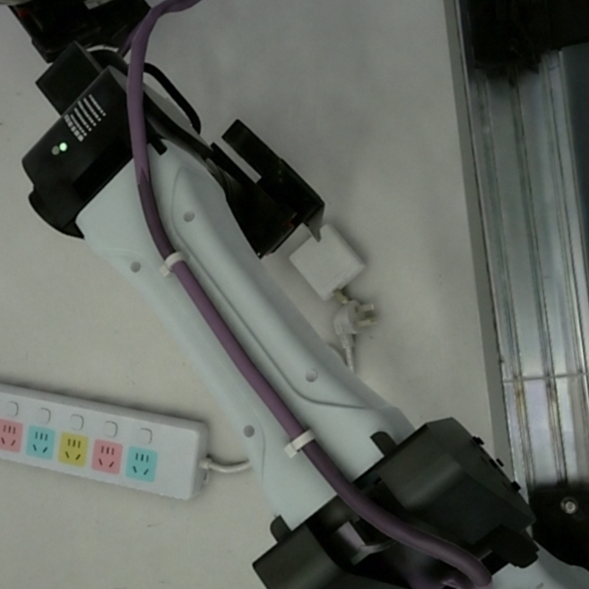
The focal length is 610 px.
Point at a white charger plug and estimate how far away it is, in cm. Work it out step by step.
Position in the image: (326, 267)
Edge pixels: (307, 239), (345, 284)
Apparent size = √((345 − 307)² + (284 − 239)²) = 59 px
Physical size ≈ 6.0 cm
Depth = focal length × physical size ÷ apparent size = 610 × 6.0 ÷ 59 = 62.0 cm
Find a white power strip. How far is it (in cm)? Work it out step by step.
Position in the image: (45, 417)
Edge pixels: (80, 476), (95, 401)
Apparent size = √((95 − 80)² + (476 − 401)²) = 76 px
Physical size ≈ 8.3 cm
Depth = focal length × physical size ÷ apparent size = 610 × 8.3 ÷ 76 = 66.6 cm
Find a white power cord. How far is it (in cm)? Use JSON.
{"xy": [342, 320], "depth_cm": 61.4}
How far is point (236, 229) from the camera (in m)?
0.305
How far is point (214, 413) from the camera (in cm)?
67.5
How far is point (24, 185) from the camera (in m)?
0.723
